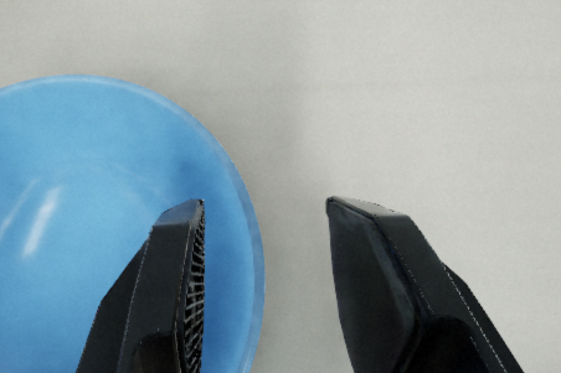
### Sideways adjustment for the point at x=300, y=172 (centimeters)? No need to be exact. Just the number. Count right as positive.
2

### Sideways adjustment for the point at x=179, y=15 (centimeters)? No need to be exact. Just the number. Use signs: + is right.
-3

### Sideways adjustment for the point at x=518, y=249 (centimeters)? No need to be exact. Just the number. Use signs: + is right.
10

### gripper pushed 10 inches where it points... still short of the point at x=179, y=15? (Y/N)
N.

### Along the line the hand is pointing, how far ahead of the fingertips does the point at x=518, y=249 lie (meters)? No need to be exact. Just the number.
0.02

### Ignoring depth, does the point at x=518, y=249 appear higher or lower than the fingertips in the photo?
Lower.

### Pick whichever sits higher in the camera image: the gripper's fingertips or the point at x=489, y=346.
The gripper's fingertips.

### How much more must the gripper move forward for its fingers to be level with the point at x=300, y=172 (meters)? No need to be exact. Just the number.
0.06

